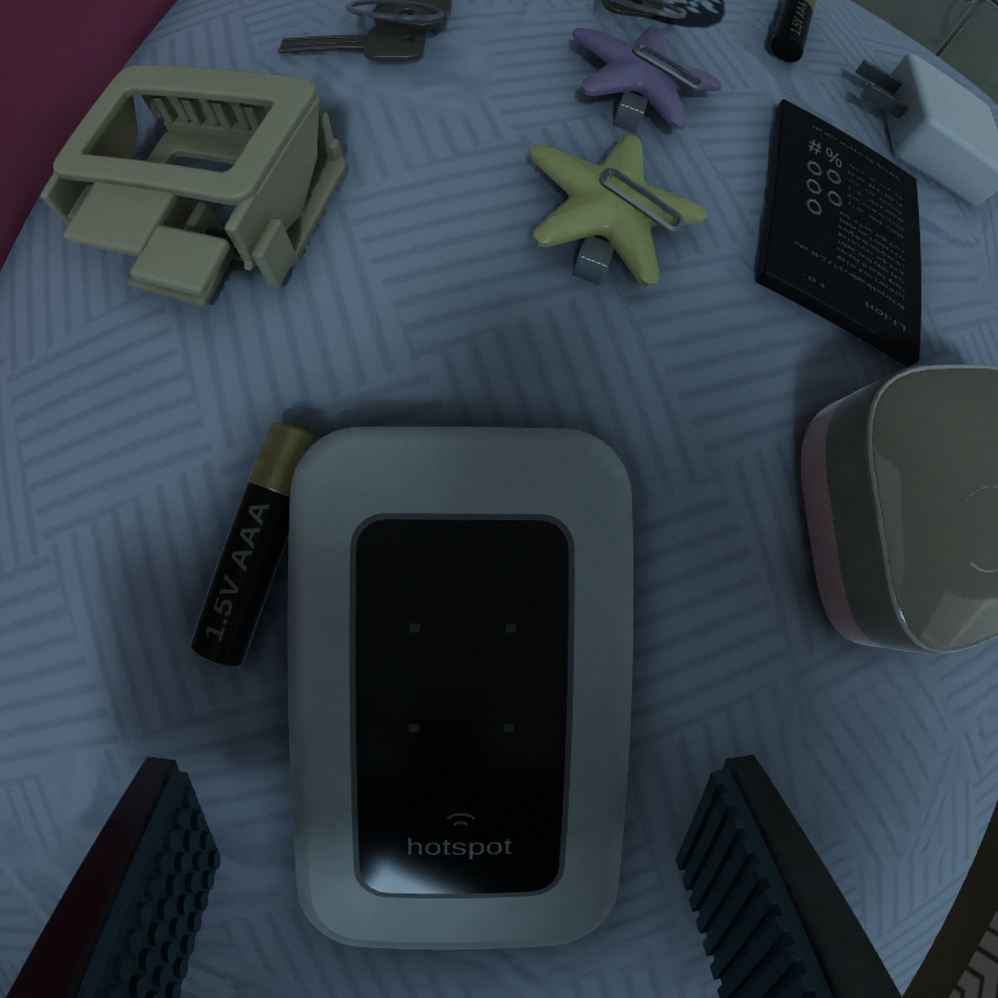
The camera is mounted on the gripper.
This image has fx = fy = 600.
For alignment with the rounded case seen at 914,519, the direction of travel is right.
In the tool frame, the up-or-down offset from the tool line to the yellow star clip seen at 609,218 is 8.8 centimetres up.
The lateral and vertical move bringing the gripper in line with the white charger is 13.5 centimetres right and 13.2 centimetres up.
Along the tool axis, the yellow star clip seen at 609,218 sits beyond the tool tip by 5.4 centimetres.
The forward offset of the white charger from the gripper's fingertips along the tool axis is 7.6 centimetres.
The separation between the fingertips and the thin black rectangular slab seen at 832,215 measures 15.1 centimetres.
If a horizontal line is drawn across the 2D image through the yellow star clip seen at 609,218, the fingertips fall below it.
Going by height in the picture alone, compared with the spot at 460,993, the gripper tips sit higher.
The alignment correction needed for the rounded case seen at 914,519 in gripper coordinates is 8.1 centimetres right and 4.2 centimetres up.
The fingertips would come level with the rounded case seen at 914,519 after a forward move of 1.1 centimetres.
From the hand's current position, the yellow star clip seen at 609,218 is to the right.
